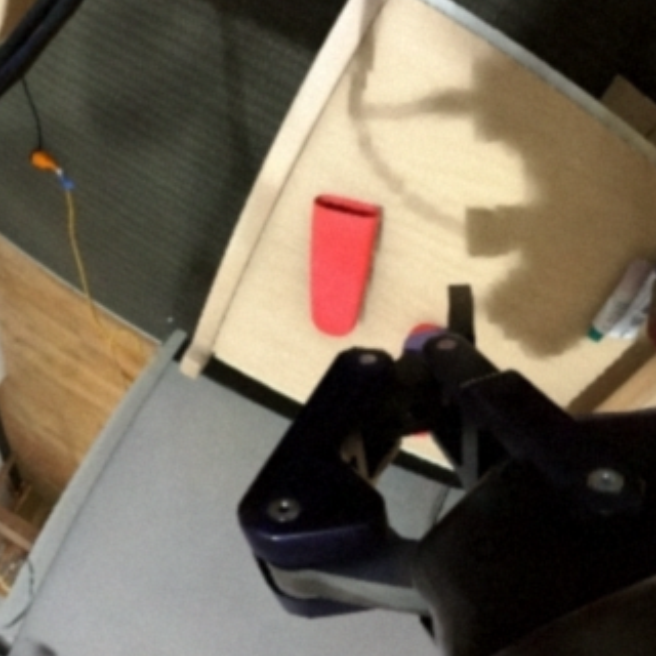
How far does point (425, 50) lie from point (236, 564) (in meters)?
1.170

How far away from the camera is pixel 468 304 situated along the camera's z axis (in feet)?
0.455

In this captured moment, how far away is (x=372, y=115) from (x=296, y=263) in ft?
0.405

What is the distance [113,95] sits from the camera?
106.8 centimetres

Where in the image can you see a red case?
[333, 312]

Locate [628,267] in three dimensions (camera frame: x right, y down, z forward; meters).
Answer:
(0.199, -0.035, 0.288)

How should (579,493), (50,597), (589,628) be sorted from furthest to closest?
(50,597)
(579,493)
(589,628)

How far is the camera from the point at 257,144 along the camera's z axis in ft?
3.436

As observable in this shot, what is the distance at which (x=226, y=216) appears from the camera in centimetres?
119.2

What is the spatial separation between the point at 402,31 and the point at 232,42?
834mm

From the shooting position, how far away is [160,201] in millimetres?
1223

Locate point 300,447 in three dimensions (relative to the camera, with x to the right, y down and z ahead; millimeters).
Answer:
(-6, 22, 91)

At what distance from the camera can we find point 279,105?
0.975m

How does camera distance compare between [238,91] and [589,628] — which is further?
[238,91]

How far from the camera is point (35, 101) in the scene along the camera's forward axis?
45.09 inches

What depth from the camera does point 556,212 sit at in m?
0.278

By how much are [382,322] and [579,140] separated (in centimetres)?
19.2

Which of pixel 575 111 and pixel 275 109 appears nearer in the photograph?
pixel 575 111
